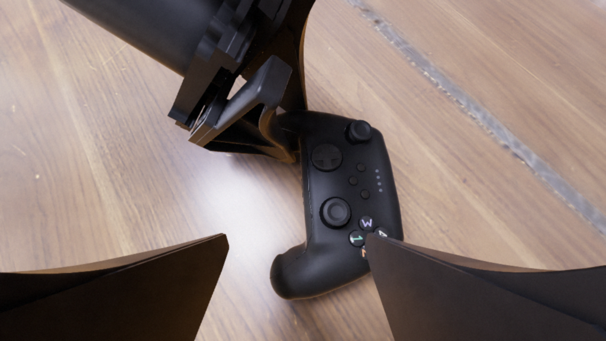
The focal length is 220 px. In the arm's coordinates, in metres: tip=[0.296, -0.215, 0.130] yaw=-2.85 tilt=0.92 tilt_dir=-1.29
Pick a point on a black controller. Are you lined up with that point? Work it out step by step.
Black controller: pixel (362, 205)
Spot straight below the gripper: (297, 241)
Offset right in the image ≈ 0.046 m
Offset up in the image ≈ 0.024 m
Image right, in the arm's axes = (cos(yaw), sin(yaw)) = (cos(-2.85), sin(-2.85)) = (-0.958, -0.287)
Image up, in the arm's axes = (-sin(yaw), cos(yaw)) = (0.287, -0.958)
Move = offset right × image right + offset up × image up = 0.046 × (-0.958, -0.287) + 0.024 × (0.287, -0.958) = (-0.037, -0.036) m
Target = tip + move = (0.296, -0.215) + (-0.037, -0.036) = (0.259, -0.251) m
Distance to move = √((-0.037)² + (-0.036)²) = 0.052 m
Lined up (within 0.02 m)? 0.052 ≥ 0.02, so no
